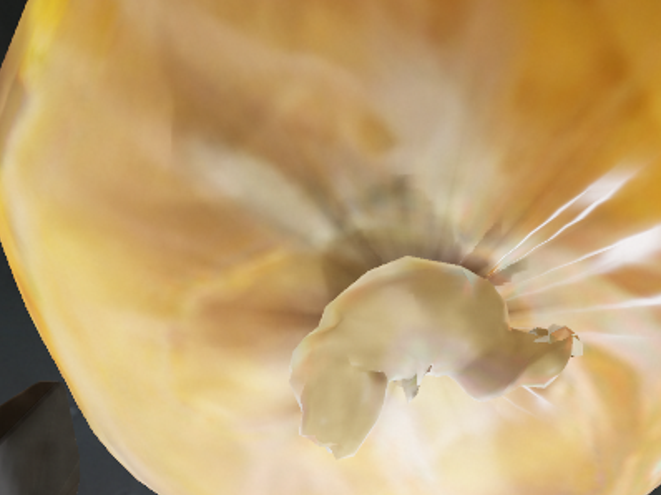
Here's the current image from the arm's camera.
Guess how far the spot at pixel x=173, y=450 is from the lens. Reply in plain English. Answer: Seen from the camera, the spot at pixel x=173, y=450 lies at a depth of 15.9 centimetres.
Along the viewing direction, how far away is the spot at pixel x=294, y=472? Reply in plain English. Answer: The spot at pixel x=294, y=472 appears at a camera distance of 15.2 centimetres.
Need depth of the spot at pixel x=135, y=82 from the camera. Reply in plain English. Answer: The distance from the camera to the spot at pixel x=135, y=82 is 14.2 centimetres.
At what distance from the camera does the spot at pixel x=188, y=173 appear? Reply in plain English. Answer: As far as I can tell, the spot at pixel x=188, y=173 is 13.9 centimetres from the camera.
Please verify whether the lens is less than 30 centimetres from the spot at pixel x=269, y=190. True or false? Answer: True
The spot at pixel x=510, y=14 from the spot at pixel x=417, y=156, distance? Reply in plain English. Answer: In the real scene, the spot at pixel x=510, y=14 and the spot at pixel x=417, y=156 are separated by 2.4 centimetres, point to point.
What's the range from the camera to the spot at pixel x=417, y=156? Reply in plain English. Answer: From where the picture was taken, the spot at pixel x=417, y=156 is about 13.3 centimetres away.
